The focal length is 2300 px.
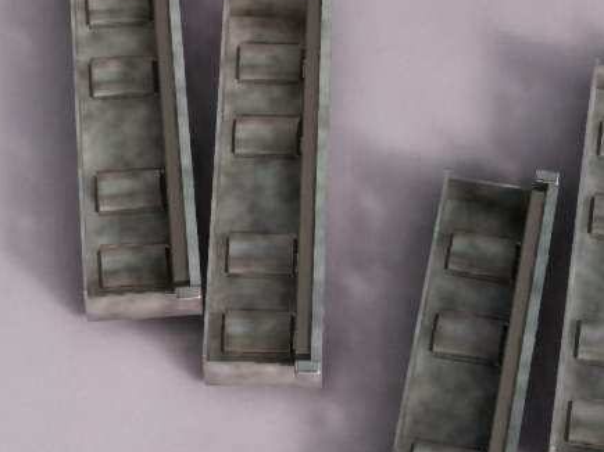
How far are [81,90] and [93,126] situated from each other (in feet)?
0.040

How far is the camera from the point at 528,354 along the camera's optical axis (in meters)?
0.544

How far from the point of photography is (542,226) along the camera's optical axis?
0.563 m

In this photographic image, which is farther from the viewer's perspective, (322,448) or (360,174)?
(360,174)

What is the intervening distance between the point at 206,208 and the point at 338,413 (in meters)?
0.067

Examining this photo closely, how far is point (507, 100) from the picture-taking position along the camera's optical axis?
60.4 cm

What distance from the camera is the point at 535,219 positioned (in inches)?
22.24

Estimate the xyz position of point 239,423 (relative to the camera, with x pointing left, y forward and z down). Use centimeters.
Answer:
(1.5, 55.3, 4.7)

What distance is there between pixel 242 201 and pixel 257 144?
0.017 metres

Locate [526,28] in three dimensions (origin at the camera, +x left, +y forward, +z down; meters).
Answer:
(-0.060, 0.617, -0.053)

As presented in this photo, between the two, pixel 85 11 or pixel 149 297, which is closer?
pixel 149 297

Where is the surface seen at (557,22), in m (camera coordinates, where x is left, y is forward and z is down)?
(-0.069, 0.618, -0.055)

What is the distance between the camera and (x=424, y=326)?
0.564 meters

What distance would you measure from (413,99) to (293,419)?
9.9 centimetres

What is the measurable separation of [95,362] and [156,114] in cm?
7.3

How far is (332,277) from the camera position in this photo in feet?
1.886

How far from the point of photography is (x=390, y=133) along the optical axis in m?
0.598

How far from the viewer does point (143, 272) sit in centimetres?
56.9

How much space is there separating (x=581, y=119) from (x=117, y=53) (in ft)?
0.404

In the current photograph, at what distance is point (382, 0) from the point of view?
0.622m
